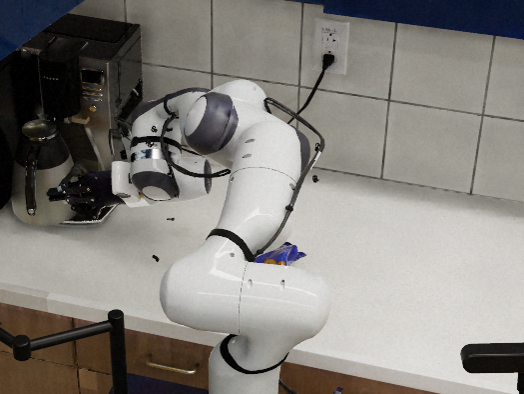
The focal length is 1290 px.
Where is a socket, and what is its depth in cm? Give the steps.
Position in the image: (323, 39)
Edge pixels: (313, 44), (348, 47)
Apparent size = √((348 − 313)² + (47 − 44)²) = 35 px
Real size ≈ 7.5 cm
Distance = focal length × real size / apparent size = 1290 × 7.5 / 35 = 276.4 cm
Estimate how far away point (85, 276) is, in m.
2.640
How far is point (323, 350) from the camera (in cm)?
245.6
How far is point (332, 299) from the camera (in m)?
2.577
